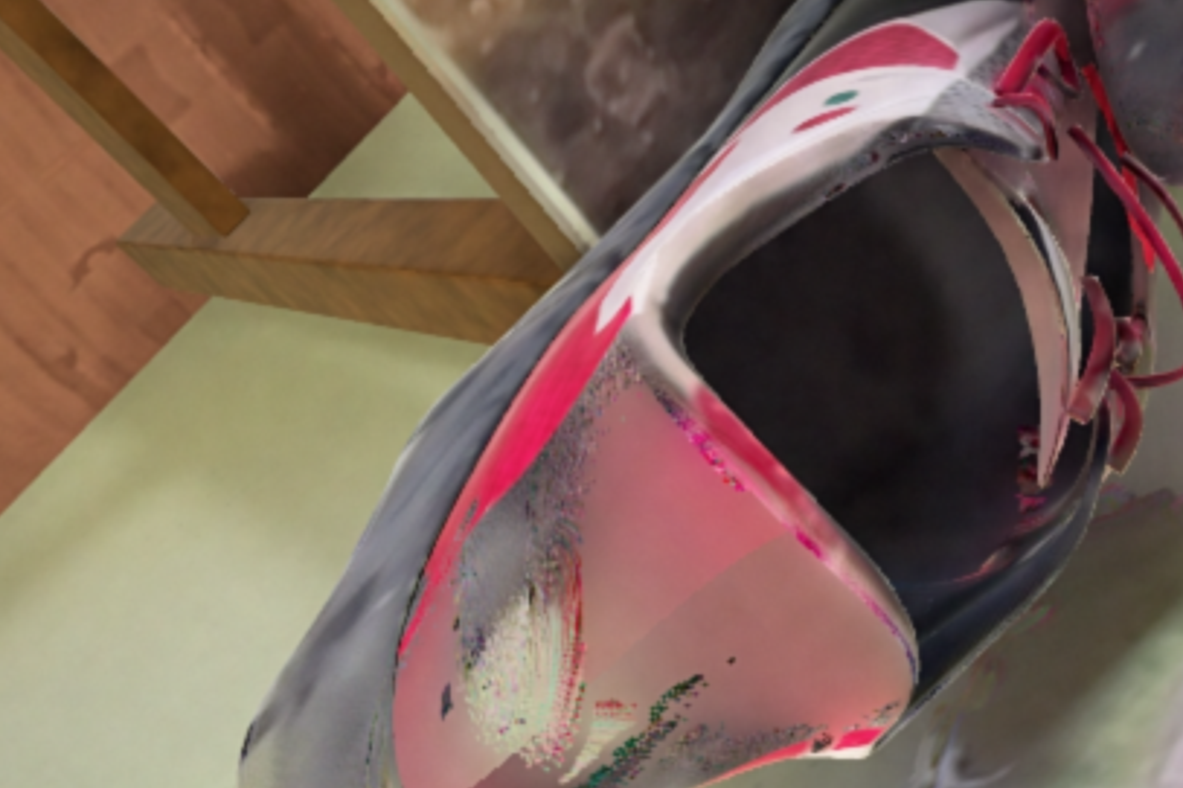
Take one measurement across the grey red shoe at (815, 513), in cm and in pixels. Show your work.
Actual size ≈ 11.9 cm
Opposite edges: (558, 282), (976, 658)
Size in pixels = √((976 - 558)² + (658 - 282)²) = 562 px
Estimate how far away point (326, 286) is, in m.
0.672
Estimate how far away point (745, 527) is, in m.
0.250
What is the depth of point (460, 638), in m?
0.281
